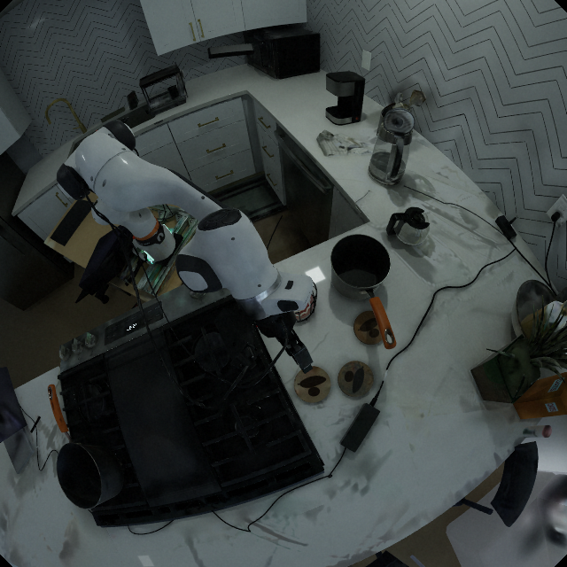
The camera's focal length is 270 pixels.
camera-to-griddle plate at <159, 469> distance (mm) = 564
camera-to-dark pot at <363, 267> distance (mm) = 819
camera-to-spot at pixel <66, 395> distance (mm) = 684
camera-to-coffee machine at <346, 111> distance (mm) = 1178
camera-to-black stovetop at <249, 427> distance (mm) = 612
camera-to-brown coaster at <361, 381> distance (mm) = 665
